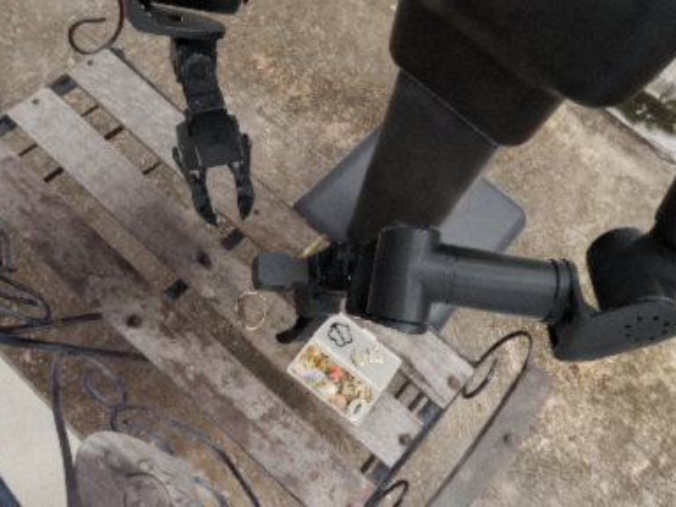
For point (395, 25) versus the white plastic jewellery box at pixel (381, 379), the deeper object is the white plastic jewellery box at pixel (381, 379).
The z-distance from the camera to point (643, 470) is 1.37m.
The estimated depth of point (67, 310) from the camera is 1.35m.
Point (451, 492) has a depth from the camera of 0.65m.
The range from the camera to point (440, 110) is 0.70m.
